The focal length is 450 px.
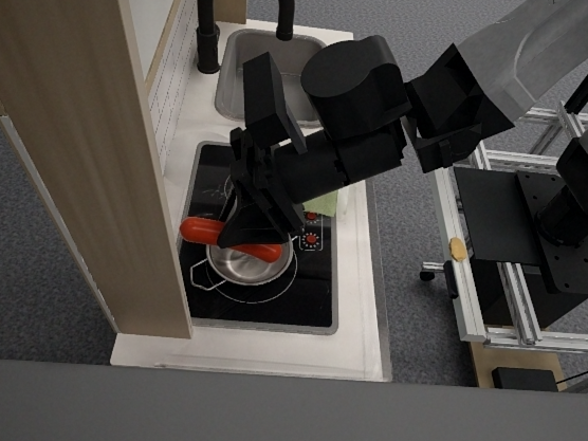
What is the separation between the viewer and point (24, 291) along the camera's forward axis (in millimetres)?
1156

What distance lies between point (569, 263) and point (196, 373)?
534 mm

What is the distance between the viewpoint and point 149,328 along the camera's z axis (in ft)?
1.497

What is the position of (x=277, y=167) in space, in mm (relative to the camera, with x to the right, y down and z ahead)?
(-14, -47, 402)

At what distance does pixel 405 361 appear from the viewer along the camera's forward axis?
1153 mm

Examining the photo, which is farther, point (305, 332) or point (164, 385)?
point (305, 332)

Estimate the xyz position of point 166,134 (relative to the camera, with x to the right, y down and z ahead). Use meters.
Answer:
(-0.170, -0.114, 0.606)

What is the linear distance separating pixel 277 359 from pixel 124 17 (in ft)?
1.212

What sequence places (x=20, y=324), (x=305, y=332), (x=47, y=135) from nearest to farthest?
(x=47, y=135)
(x=305, y=332)
(x=20, y=324)

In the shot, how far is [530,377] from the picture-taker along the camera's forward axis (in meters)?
1.034

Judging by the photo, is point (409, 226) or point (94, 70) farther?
point (409, 226)

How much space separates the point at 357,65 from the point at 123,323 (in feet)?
1.079

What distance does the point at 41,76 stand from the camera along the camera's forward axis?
216mm

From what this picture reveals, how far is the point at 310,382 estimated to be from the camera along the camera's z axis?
21.1 centimetres

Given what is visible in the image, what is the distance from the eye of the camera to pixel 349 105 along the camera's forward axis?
330 mm

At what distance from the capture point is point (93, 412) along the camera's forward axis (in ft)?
0.636

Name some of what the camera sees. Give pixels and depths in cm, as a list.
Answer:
- hotdog (195, 228): 45.6 cm

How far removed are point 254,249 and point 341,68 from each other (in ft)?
0.729
